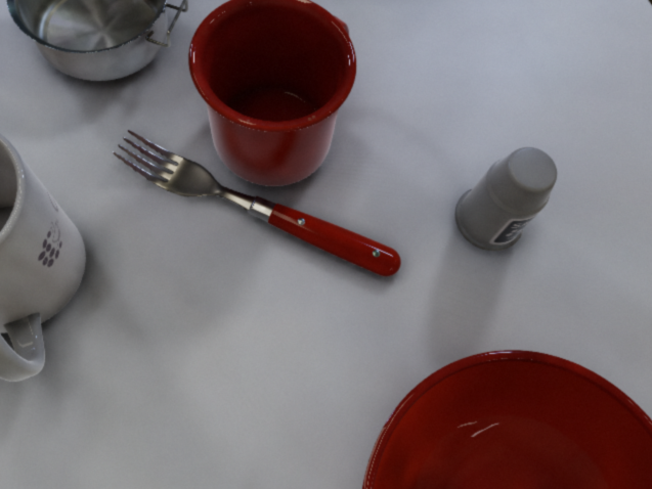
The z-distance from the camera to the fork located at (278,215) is 36 centimetres.
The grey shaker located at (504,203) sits 33 centimetres from the camera.
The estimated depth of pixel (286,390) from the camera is 34 centimetres.
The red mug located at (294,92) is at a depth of 41 centimetres.
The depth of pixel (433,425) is 32 centimetres.
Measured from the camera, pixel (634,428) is 30 centimetres away.
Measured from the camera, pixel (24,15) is 38 centimetres away.
